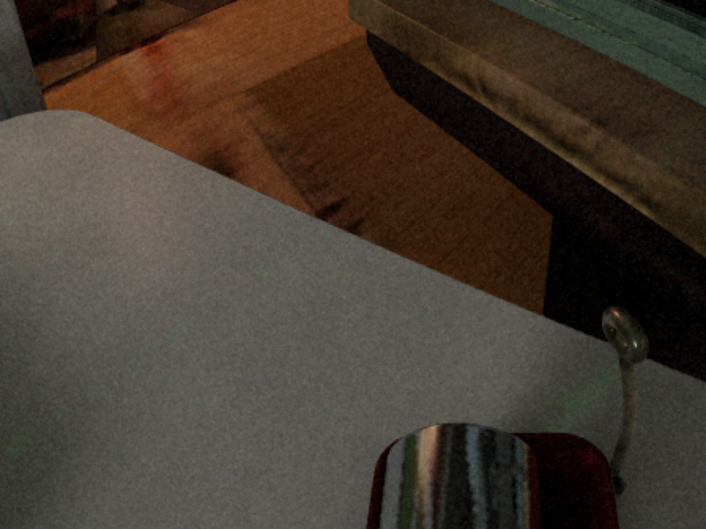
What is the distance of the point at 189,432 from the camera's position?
19.9 cm

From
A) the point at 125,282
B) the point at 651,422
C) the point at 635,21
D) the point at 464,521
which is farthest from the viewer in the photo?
the point at 635,21

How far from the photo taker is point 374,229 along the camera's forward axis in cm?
146.7

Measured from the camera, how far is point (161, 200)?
12.04 inches

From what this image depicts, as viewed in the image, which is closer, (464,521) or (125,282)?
(464,521)

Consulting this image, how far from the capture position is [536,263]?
130.4 cm

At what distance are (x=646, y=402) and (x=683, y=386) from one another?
0.015m

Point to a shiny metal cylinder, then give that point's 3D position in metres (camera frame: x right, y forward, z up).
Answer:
[467, 487], at (0.019, 0.104, -0.039)

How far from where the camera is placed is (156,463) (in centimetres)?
19.1

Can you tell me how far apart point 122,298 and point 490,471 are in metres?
0.192

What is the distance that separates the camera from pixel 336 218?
151.8 centimetres

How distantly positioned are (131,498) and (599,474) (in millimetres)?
140

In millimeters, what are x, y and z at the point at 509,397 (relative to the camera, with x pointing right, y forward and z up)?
(49, 193, -43)

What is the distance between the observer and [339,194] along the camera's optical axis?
159.2 centimetres

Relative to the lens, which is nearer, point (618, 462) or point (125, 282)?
point (618, 462)

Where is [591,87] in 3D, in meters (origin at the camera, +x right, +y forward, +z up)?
(0.131, 0.321, 0.099)

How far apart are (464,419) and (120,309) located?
0.479ft

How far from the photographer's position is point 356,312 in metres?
0.231
